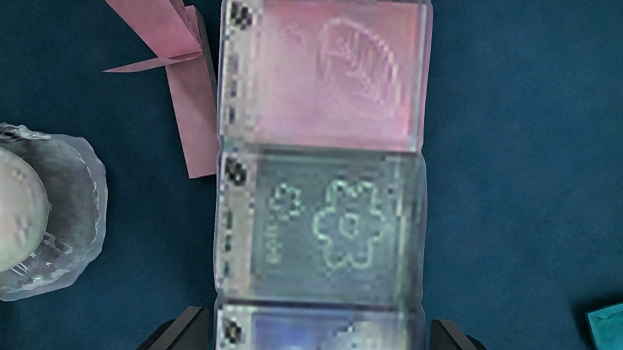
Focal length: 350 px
Input: How far is the spot at (275,79) located from the spot at (381,336) in cm? No need to be exact. Answer in JSON.
Output: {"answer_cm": 10}
Input: Please report the distance between the lens and the spot at (62,46). [cm] No need to be exact. Answer in JSON.
Output: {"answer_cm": 17}
Input: Compute the depth of the spot at (198,39) in camera coordinates. [cm] No need to be exact. Answer in JSON.
Output: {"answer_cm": 16}
Input: In this picture, how far from the camera is the spot at (74,21) in cm? No need to be exact. Answer in JSON.
Output: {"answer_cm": 17}
Input: Depth of the spot at (384,74) from the viewer in cm? No need to be exact. Answer in JSON.
Output: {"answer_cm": 12}
Input: how far away is the spot at (381,336) from the camera in this shot
[cm] No need to be exact. Answer in JSON.
Output: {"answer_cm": 12}
